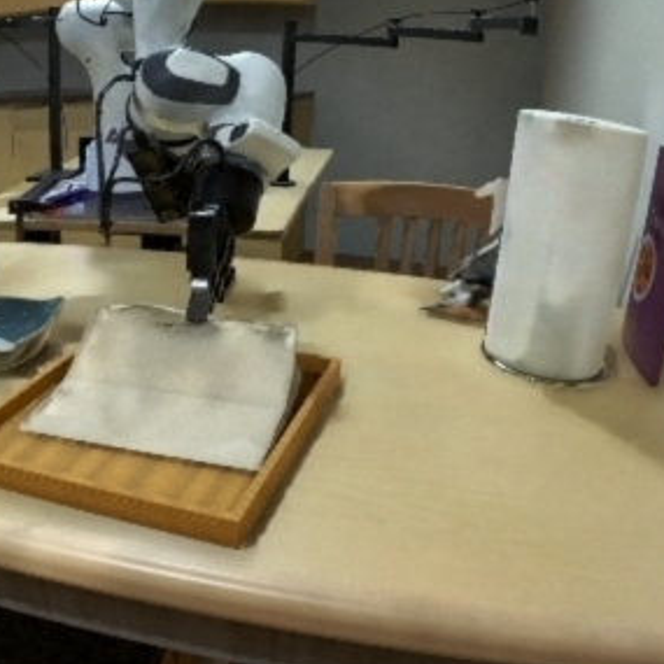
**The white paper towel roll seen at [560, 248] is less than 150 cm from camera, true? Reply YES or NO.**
YES

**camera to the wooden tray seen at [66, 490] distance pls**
51.4 cm

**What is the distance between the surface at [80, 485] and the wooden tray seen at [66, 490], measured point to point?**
1.6 cm

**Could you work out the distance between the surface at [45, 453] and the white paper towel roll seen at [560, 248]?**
54.2 cm

